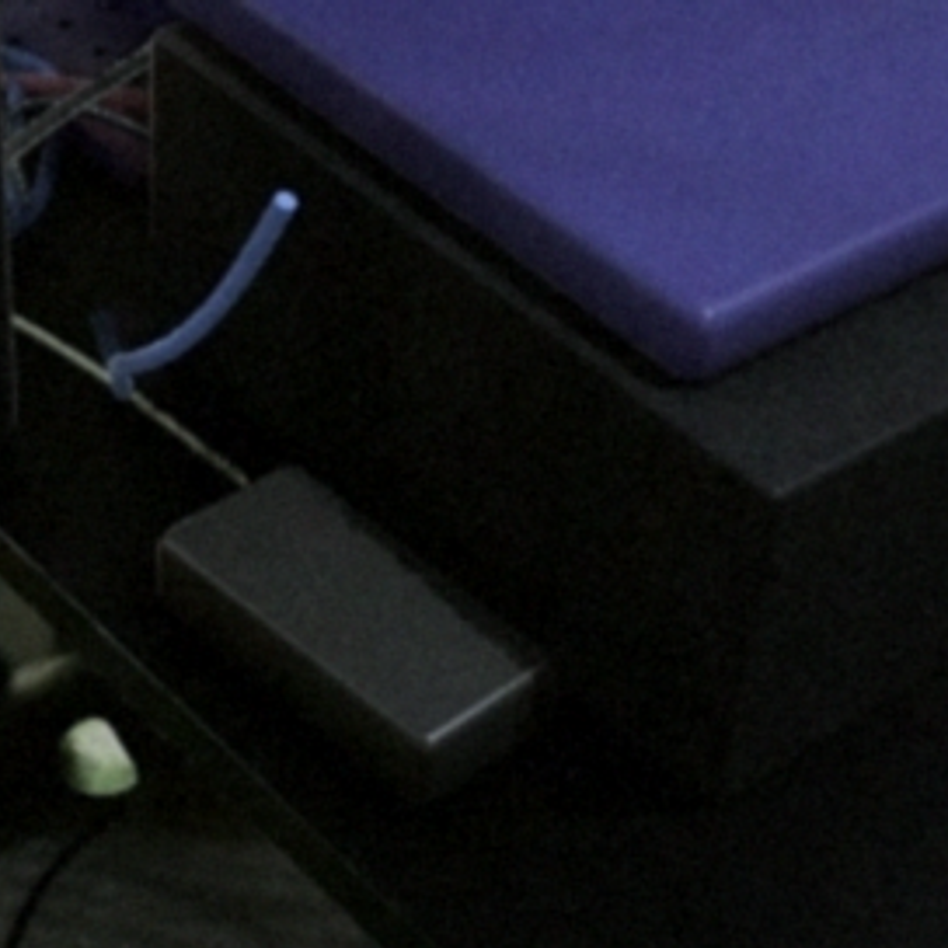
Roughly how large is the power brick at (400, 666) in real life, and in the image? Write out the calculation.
Actual span ≈ 13.2 cm
Endpoints: (204, 509), (508, 752)
Span in pixels = sqrt((508 - 204)^2 + (752 - 509)^2) = 389 px
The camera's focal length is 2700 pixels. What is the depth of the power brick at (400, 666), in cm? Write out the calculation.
Distance = focal length * actual span / span in pixels = 2700 * 13.2 / 389 = 91.6 cm
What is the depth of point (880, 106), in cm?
86.9
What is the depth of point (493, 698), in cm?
83.9
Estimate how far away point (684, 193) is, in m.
0.823
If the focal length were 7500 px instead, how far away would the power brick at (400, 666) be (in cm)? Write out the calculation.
Distance = focal length * actual span / span in pixels = 7500 * 13.2 / 389 = 254.5 cm
